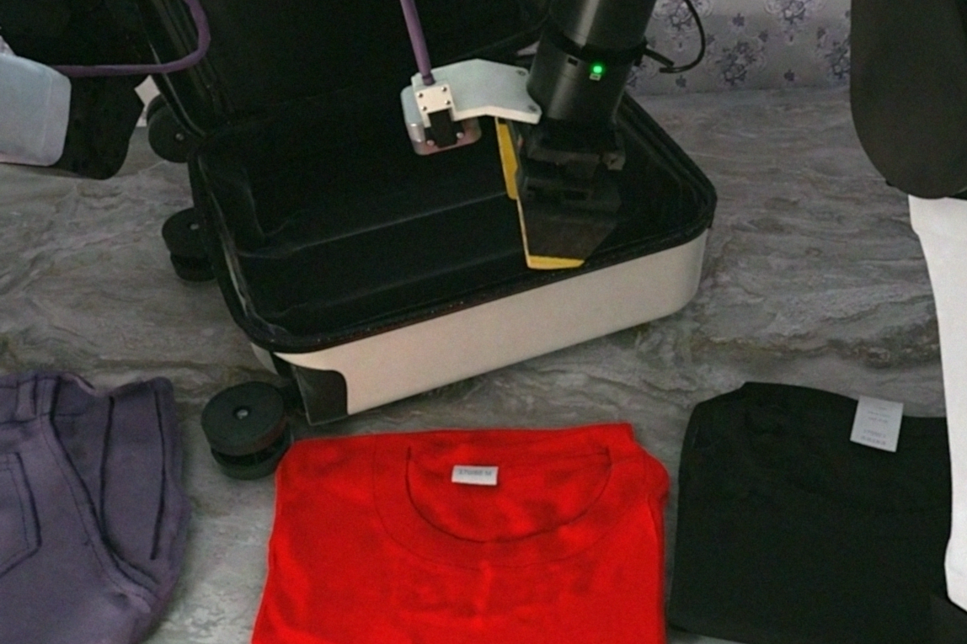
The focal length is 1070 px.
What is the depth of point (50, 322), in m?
0.904
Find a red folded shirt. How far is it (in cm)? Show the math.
Pixel: (424, 585)
Opposite edges: (267, 565), (664, 551)
Apparent span = √((664 − 267)² + (565 − 551)²) = 397 px
Real span ≈ 24.9 cm
Distance from the camera = focal length × real span / apparent span = 1070 × 24.9 / 397 = 67.1 cm
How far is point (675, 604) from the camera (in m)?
0.636
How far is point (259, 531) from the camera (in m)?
0.717
